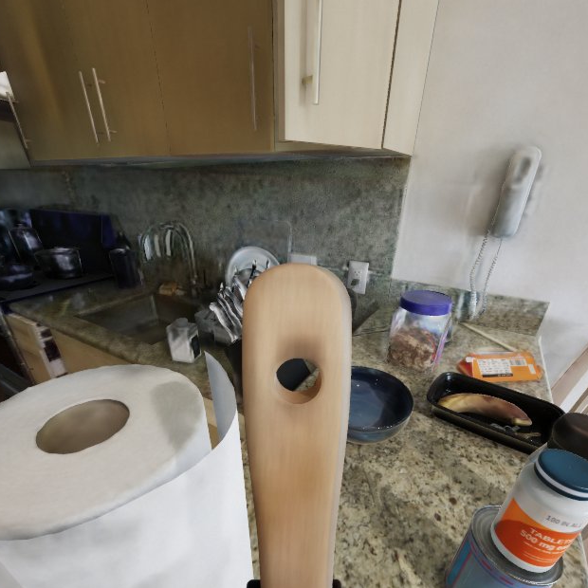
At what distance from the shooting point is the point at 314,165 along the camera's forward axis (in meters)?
1.182

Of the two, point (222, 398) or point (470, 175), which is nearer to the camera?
point (222, 398)

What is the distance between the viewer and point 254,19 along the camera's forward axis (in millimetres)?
863

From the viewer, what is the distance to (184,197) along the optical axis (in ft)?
5.036

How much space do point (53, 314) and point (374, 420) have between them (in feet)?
4.787

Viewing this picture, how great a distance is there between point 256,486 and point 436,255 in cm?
108.9

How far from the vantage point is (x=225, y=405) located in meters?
0.249

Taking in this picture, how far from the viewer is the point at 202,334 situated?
1.177 meters

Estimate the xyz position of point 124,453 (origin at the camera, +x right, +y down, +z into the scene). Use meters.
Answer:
(-0.091, 0.089, 0.148)

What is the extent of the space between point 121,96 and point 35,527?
131.7 centimetres

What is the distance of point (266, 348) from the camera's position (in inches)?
3.26

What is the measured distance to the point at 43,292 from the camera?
62.61 inches

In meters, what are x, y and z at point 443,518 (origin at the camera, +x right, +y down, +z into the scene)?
(0.207, 0.320, 0.369)

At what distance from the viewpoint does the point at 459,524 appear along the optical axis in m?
0.360

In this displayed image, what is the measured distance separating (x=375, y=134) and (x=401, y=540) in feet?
2.523

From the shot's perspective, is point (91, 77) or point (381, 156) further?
point (91, 77)

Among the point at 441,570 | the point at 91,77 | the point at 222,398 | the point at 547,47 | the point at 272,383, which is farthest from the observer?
the point at 91,77
